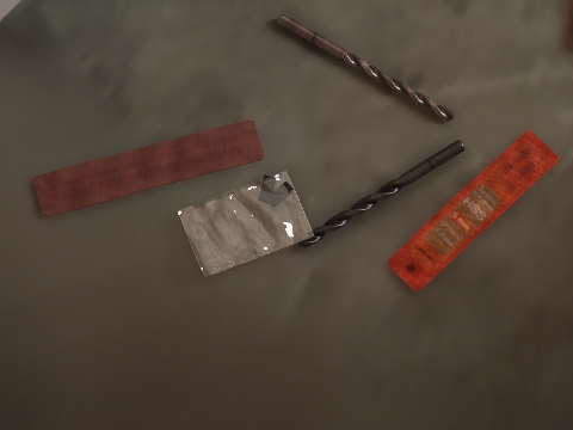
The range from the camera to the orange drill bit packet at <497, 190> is 1.31 m.
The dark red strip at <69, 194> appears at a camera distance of 1.30 m.
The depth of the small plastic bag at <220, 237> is 1.29 m.
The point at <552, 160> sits 1.32 m from the camera.
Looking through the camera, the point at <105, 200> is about 1.30 m away.
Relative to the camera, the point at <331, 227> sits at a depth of 1.30 m.
